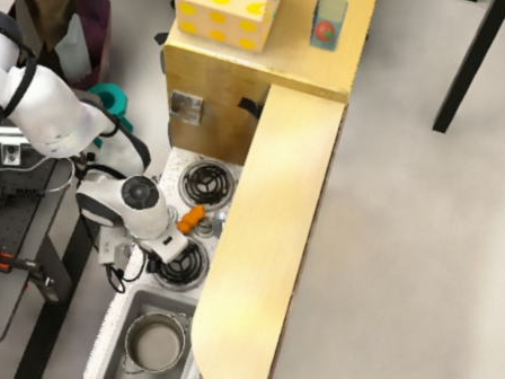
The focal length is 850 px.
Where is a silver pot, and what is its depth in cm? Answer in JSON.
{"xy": [161, 332], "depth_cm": 194.9}
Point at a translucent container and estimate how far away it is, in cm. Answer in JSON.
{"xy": [328, 16], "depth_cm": 172.1}
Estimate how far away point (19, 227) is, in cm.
181.2
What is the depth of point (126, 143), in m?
1.652
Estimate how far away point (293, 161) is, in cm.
163.6
